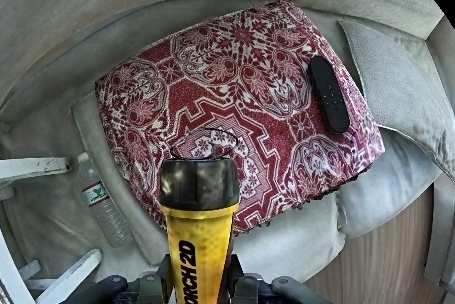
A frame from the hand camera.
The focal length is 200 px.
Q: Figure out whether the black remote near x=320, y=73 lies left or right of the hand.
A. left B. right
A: B
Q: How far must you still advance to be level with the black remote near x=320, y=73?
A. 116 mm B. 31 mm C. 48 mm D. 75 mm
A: D
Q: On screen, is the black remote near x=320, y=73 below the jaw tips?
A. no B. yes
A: A
